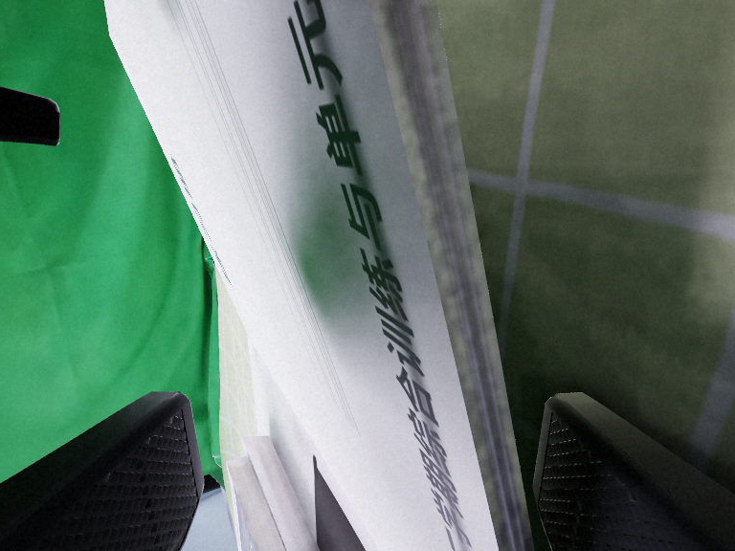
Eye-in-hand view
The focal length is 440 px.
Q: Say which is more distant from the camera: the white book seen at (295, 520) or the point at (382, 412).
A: the white book seen at (295, 520)
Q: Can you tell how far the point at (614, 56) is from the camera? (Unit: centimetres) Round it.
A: ~6 cm
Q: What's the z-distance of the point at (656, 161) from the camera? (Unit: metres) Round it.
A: ~0.06 m
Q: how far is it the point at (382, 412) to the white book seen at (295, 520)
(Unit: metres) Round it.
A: ~0.23 m
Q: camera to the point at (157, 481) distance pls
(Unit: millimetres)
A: ~64 mm
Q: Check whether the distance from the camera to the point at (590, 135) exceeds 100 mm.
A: no
